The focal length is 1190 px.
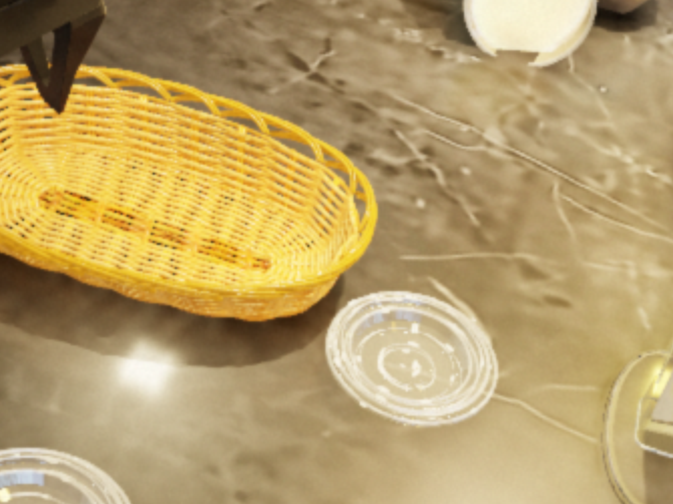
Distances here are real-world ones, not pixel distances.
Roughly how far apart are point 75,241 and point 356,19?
0.32 meters

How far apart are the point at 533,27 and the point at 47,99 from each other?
0.41 m

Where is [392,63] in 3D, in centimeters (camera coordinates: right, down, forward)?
(4.0, -13.2, 83.9)

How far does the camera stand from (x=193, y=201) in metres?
0.69

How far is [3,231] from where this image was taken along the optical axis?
22.85 inches

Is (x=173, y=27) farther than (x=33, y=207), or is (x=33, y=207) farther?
(x=173, y=27)

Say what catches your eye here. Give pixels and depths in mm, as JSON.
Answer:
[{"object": "orange woven basket", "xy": [300, 282], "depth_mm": 589}]

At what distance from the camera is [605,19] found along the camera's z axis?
94.7cm

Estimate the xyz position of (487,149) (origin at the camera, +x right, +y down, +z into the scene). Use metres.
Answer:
(0.100, -0.068, 0.787)

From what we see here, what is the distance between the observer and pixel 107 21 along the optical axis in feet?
2.65

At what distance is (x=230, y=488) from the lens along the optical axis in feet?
1.82

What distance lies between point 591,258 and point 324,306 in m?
0.18

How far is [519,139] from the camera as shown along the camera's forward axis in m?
0.80

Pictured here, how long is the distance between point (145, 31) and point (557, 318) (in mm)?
337

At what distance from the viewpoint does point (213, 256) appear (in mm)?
662

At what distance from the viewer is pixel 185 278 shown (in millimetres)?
640
